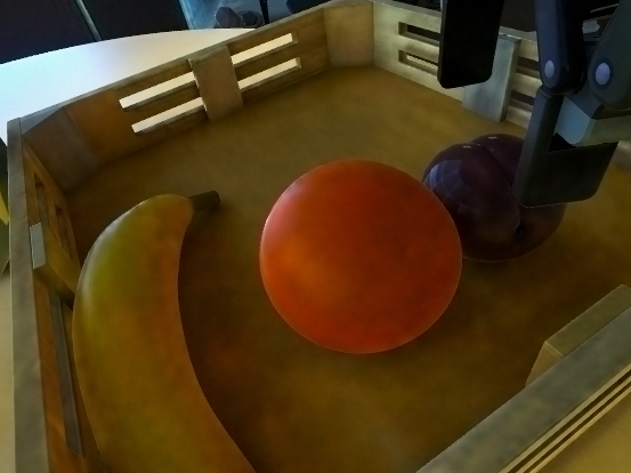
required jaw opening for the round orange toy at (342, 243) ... 6.6 cm
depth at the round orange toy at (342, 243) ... 12.3 cm
